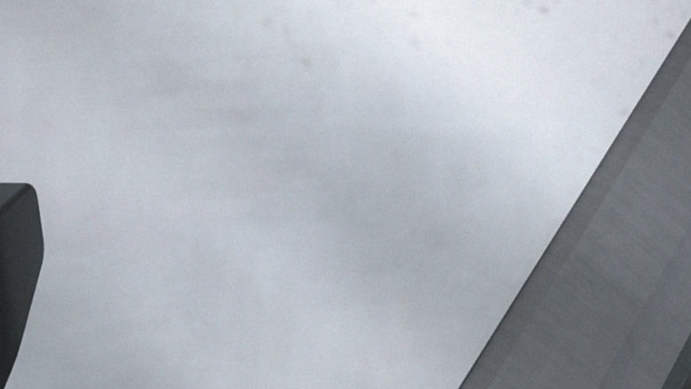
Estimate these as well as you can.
the spot at pixel (615, 181) observed depth - 0.256 metres.
farther item, the spot at pixel (0, 226) vs the spot at pixel (551, 289) - The spot at pixel (551, 289).
the spot at pixel (663, 329) camera range - 0.256 metres.
farther object (the spot at pixel (671, 46) | the spot at pixel (536, 372)) - The spot at pixel (671, 46).
distance from camera to the spot at pixel (507, 376) - 0.230 metres.
distance from the spot at pixel (671, 46) to the spot at pixel (551, 289) - 0.092 metres.
